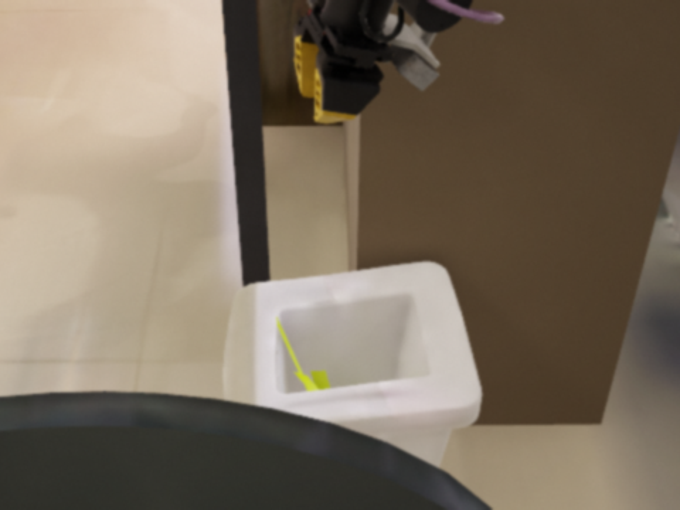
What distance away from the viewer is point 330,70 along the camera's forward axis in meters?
0.922

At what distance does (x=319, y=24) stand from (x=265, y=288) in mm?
450

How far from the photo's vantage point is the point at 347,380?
1.385 m

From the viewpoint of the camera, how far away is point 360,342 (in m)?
1.334

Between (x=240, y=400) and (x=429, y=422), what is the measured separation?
0.706ft

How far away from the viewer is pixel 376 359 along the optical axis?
136.3cm

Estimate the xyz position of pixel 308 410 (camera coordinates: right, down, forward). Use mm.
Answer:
(-36, 173, 1141)

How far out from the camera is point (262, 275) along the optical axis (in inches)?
60.74

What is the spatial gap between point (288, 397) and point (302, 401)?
1.8 centimetres

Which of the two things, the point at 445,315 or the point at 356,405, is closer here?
the point at 356,405

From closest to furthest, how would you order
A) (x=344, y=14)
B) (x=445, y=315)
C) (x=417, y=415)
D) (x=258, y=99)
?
(x=344, y=14), (x=417, y=415), (x=445, y=315), (x=258, y=99)

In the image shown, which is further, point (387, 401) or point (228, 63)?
point (228, 63)

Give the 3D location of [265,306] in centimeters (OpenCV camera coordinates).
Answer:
(-9.3, 6.4, 127.4)

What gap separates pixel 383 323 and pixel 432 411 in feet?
0.674

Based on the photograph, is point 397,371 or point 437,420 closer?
point 437,420

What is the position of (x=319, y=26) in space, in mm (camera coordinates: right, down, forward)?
(-19, -208, 932)

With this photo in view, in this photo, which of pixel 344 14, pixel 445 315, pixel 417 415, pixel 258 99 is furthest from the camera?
pixel 258 99

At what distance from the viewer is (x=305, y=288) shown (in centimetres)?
129.4

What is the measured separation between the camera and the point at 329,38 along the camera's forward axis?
91.3cm

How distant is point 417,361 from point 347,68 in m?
0.447

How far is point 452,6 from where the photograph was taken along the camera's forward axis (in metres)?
0.816

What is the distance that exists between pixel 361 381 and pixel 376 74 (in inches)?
22.14

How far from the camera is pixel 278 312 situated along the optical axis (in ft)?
4.160
